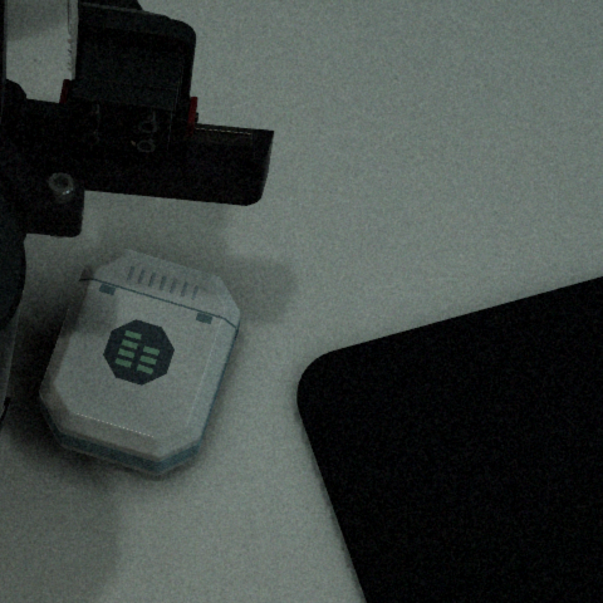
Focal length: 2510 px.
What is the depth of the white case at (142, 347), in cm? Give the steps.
Actual size ≈ 5.6 cm
Endpoints: (106, 460), (171, 262)
Size in the image = √((171 − 106)² + (460 − 262)²) = 208 px
Distance = focal length × actual size ÷ size in the image = 2510 × 5.6 ÷ 208 = 67.6 cm
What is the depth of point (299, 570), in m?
0.664
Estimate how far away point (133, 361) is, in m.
0.663
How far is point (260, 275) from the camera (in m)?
0.697
